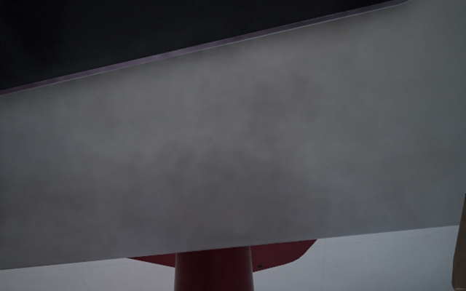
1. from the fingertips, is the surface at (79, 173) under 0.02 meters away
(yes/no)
No
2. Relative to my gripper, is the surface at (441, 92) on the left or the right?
right
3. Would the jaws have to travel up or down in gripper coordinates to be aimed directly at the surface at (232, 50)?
up
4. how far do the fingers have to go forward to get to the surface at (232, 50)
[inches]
1.4
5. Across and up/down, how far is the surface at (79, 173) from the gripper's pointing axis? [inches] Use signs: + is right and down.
-1.3, 0.4
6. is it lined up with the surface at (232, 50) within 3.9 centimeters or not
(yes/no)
Yes
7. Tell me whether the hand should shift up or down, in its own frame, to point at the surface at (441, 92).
up
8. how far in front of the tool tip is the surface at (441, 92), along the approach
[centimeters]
4.1
